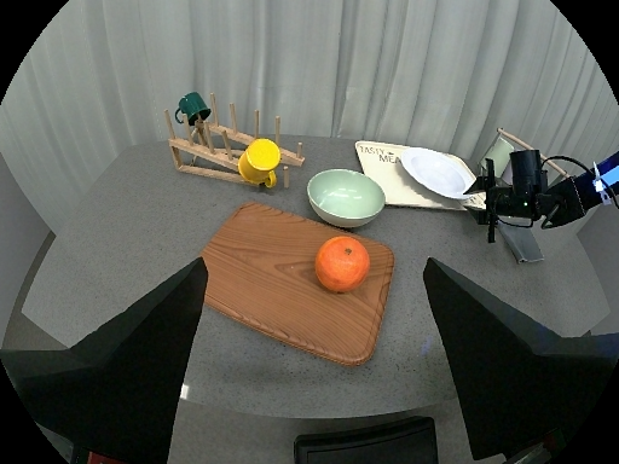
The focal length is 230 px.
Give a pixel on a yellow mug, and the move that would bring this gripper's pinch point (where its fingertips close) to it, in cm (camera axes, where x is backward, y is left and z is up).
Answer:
[265, 151], offset (-32.0, 8.5, 16.5)

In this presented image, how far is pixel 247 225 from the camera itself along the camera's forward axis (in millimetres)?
401

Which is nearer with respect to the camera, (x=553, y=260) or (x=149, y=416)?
(x=149, y=416)

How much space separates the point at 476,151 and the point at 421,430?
1069mm

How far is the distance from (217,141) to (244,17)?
1.311 ft

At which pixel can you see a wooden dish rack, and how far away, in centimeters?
(232, 134), 52.9 centimeters

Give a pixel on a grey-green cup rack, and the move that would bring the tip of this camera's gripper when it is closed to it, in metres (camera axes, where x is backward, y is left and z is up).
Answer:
(480,166), offset (-0.526, -0.579, 0.240)

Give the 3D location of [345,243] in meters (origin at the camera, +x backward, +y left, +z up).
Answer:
(-0.290, -0.045, -0.015)

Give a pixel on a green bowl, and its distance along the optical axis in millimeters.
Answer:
(331, 189), 471 millimeters

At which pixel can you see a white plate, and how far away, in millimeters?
(432, 172), 570 millimeters

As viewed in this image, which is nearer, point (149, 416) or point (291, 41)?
point (149, 416)

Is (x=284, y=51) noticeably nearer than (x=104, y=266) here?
No

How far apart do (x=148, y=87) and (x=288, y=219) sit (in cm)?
71.5

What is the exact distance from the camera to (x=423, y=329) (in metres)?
0.304

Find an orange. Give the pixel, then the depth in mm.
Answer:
[339,266], 276 mm

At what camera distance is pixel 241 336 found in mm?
291

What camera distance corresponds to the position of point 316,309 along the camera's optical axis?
1.009 ft

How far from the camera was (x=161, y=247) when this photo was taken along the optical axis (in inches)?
14.86

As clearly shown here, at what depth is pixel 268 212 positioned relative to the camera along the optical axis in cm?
42.4

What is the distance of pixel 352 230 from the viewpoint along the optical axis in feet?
1.400

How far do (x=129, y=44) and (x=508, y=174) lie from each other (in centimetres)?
129.3

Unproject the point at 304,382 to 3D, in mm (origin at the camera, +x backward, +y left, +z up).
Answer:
(-255, 7, -196)

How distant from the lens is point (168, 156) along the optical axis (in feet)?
1.917
